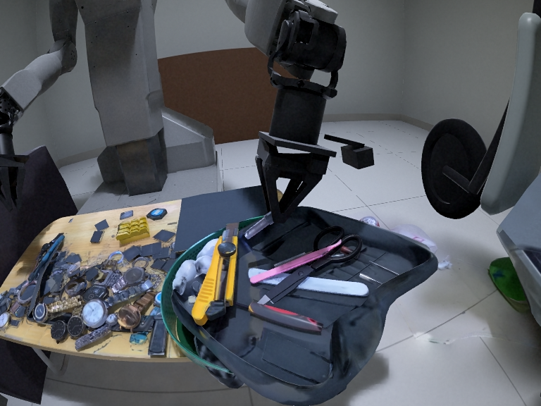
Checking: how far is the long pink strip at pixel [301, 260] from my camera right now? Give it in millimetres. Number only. 306
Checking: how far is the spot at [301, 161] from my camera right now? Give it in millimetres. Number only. 278
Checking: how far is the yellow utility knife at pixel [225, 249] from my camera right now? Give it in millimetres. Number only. 310
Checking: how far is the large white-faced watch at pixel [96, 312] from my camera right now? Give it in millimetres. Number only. 278
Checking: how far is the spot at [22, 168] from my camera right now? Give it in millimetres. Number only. 299
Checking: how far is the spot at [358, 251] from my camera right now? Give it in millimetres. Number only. 300
